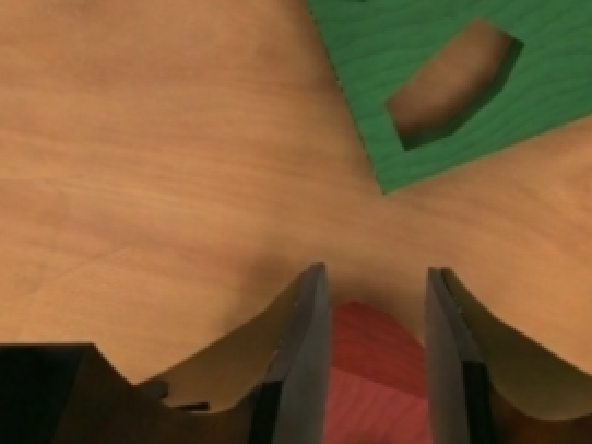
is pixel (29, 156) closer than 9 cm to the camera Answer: Nope
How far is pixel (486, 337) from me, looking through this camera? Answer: Approx. 9.4 cm
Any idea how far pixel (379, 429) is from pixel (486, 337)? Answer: Approx. 11.2 cm
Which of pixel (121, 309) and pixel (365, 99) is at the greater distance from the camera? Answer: Pixel (121, 309)
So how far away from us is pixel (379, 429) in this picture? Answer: Approx. 19.7 cm
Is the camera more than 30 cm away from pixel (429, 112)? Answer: Nope
